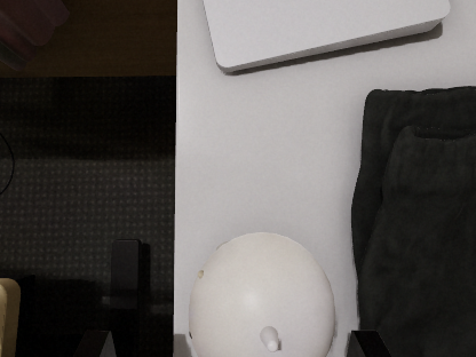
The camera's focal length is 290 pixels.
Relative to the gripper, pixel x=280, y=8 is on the right.
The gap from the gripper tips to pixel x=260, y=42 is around 12.8 cm.
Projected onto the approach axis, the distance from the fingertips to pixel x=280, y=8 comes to 9.0 cm.
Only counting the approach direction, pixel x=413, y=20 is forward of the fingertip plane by 8.2 cm.
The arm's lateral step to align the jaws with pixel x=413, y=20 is 8.8 cm right.
